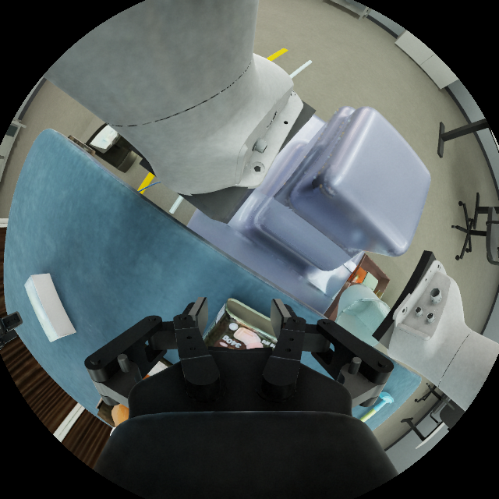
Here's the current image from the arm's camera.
Question: what's the in-plane offset to the white box near column 53, row 308 from the tool tip's line
Answer: Adjust 36.8 centimeters left and 6.9 centimeters down.

Question: How far the fingers are from point column 47, row 286?
Answer: approx 39.5 centimeters

Question: What left/right and up/down correction puts point column 366, row 203 dead ahead of the jaws?
Answer: Just 16.9 centimeters right and 10.4 centimeters up.

Question: By how much should the gripper move forward to bring its tips level with the white box near column 53, row 308?
Answer: 6.6 centimeters from the fingertips.

Question: How much more forward travel do the fingers need to be level with point column 171, row 171?
Answer: 2.0 centimeters forward.

Question: what depth is point column 366, row 203 at
Answer: About 21.0 centimeters from the camera.

Question: Is point column 171, row 171 further left than the gripper is? True or false?
Answer: True.

Question: Vertical offset of point column 171, row 171 w.r.t. gripper axis, end-effector frame.
Answer: 12.0 centimeters up relative to the gripper axis.

